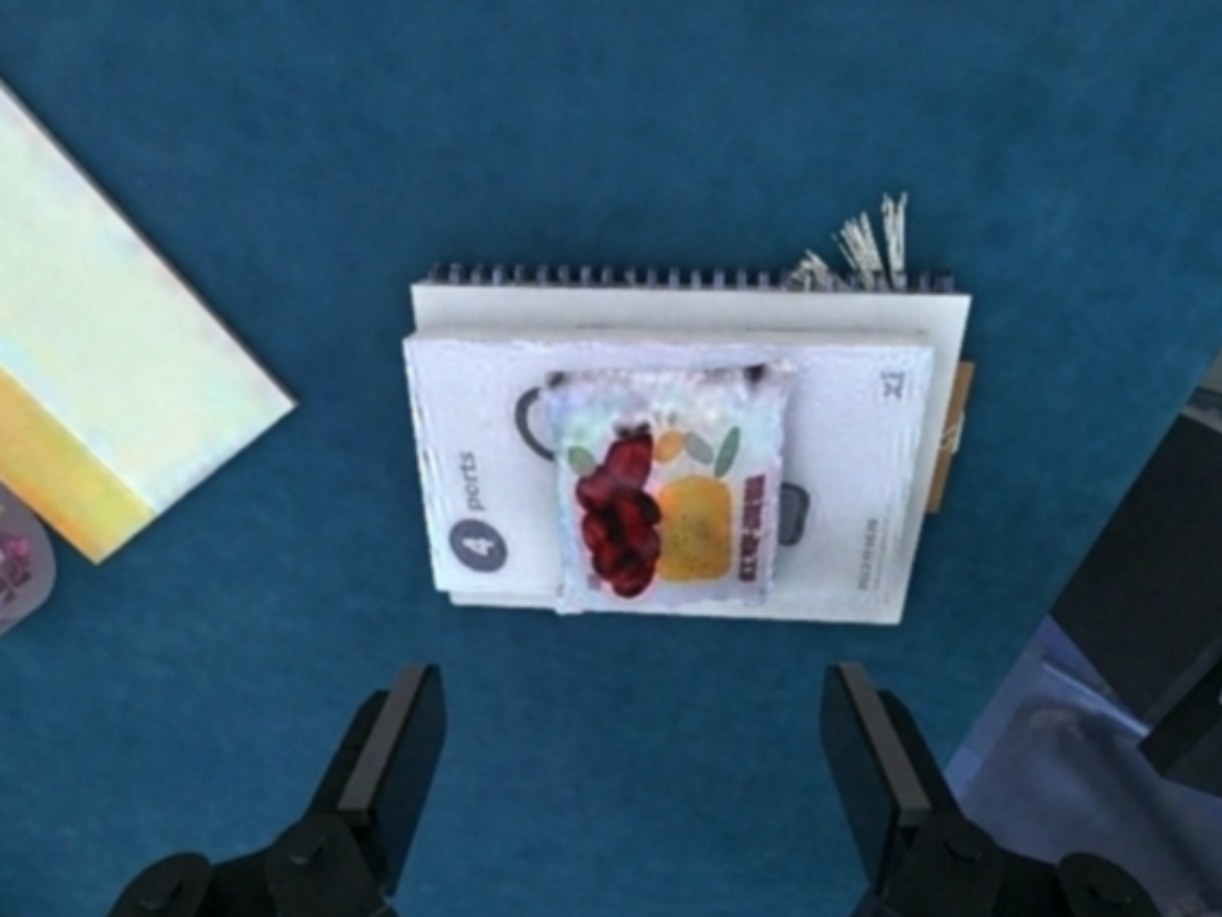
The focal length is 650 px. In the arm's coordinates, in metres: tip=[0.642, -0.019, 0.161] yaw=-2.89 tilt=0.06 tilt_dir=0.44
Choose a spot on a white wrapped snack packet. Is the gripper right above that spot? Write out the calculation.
White wrapped snack packet: at (659, 456)
Spot straight below the gripper: (645, 504)
Gap right in the picture ~ 0.004 m
Gap up in the picture ~ 0.016 m
Picture right, in the arm's axes = (cos(yaw), sin(yaw)) = (cos(-2.89), sin(-2.89)) = (-0.969, -0.249)
Picture up, in the arm's axes = (-sin(yaw), cos(yaw)) = (0.249, -0.969)
Move = gap right * picture right + gap up * picture up = 0.004 * (-0.969, -0.249) + 0.016 * (0.249, -0.969) = (0.000, -0.017) m
Goal = tip + move = (0.642, -0.019) + (0.000, -0.017) = (0.642, -0.036) m
Length of the move = sqrt(0.000**2 + (-0.017)**2) = 0.017 m
Lined up (within 0.02 m)? 0.017 < 0.02, so yes
